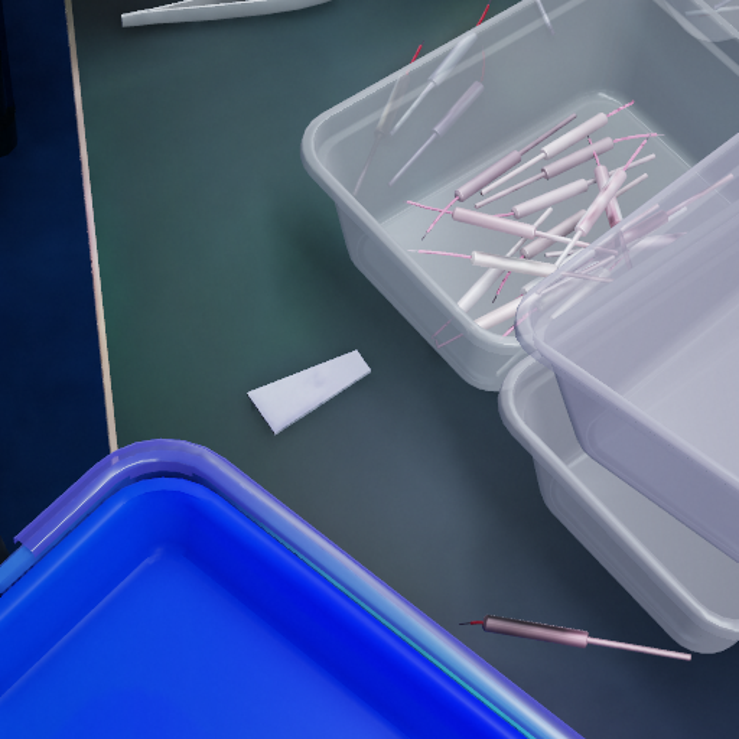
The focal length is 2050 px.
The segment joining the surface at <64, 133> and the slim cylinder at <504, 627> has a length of 125.5 cm.
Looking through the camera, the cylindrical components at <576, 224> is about 87.2 cm away.
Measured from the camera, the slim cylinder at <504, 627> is 70.8 cm away.
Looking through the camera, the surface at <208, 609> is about 67.3 cm away.
